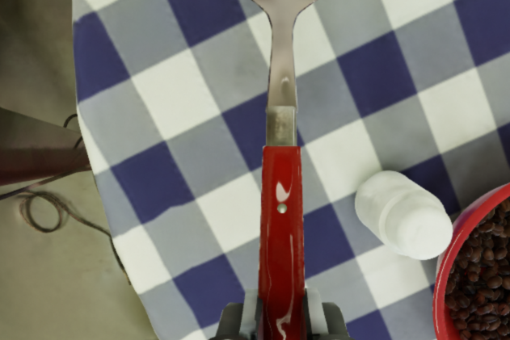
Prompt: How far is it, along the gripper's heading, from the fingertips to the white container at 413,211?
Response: 0.063 metres

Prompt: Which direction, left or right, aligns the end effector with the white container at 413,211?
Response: right

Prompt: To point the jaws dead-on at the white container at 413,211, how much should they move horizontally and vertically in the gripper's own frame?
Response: right: 0.069 metres, up: 0.025 metres

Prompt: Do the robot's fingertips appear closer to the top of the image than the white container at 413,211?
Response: no

